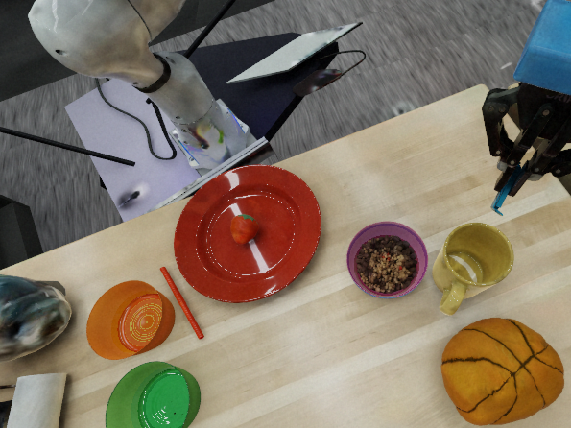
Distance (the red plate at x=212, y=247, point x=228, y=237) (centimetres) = 3.3
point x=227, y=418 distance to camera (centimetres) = 40.7
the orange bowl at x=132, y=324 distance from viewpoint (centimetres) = 52.7
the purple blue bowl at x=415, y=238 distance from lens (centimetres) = 40.4
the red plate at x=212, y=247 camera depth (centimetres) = 55.4
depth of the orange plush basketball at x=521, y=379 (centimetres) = 22.6
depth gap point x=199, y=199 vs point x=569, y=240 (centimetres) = 22.3
